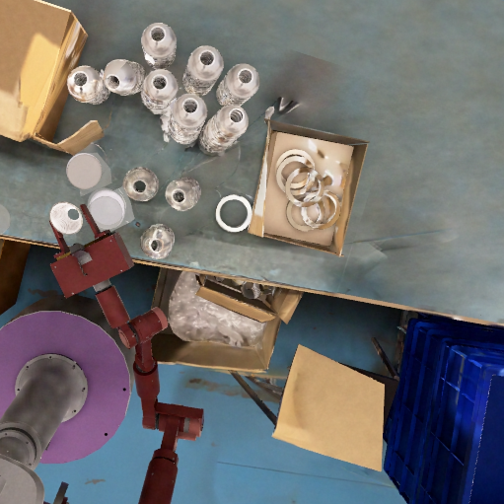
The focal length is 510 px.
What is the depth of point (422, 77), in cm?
129.4
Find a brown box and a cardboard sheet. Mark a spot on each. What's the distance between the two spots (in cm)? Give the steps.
Brown box: pixel (12, 46), depth ~ 106.8 cm
Cardboard sheet: pixel (318, 393), depth ~ 160.1 cm
Offset across the image ~ 120.1 cm
Depth offset = 160.1 - 106.8 = 53.3 cm
Straight-line distance = sqrt(offset across the image**2 + depth offset**2) = sqrt(120.1**2 + 53.3**2) = 131.4 cm
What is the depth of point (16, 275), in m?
1.988
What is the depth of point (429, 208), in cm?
131.6
